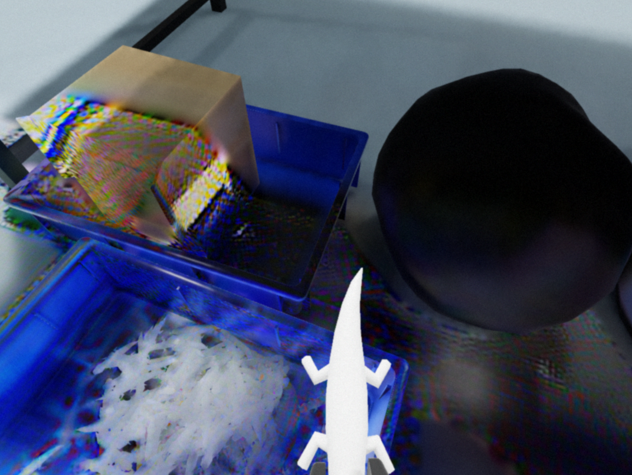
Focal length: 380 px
Could you estimate how far the spot at (182, 360) is from the camera?
66.9 centimeters
Tell me how far into the scene the cardboard box at (172, 183) sits, measured from the camera.
61.1 centimeters
How much more depth does the spot at (96, 452) have than the spot at (514, 278)?
8.2 centimeters
i need the depth for the spot at (120, 469)
59.6 centimeters
Give an estimate of the distance between the cardboard box at (172, 183) and the spot at (514, 278).
54.0 centimeters
